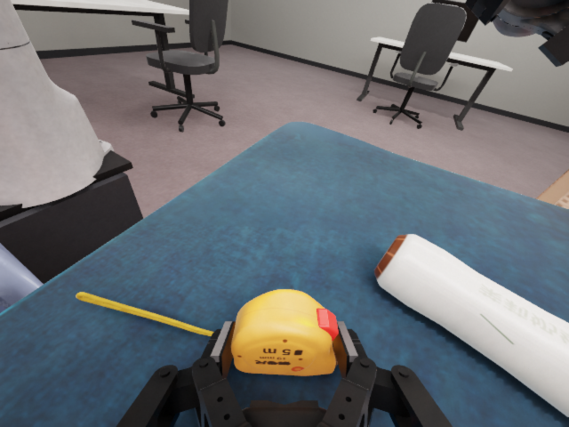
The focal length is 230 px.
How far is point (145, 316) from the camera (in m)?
0.177
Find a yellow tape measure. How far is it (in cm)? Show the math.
Location: (300, 326)
Edges: (233, 330), (337, 333)
Span in pixels = √((337 − 233)² + (333 − 330)²) = 104 px
Physical span ≈ 6.7 cm
Depth = focal length × physical span / span in pixels = 230 × 6.7 / 104 = 14.8 cm
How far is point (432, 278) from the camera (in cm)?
19.4
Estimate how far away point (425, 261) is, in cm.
20.0
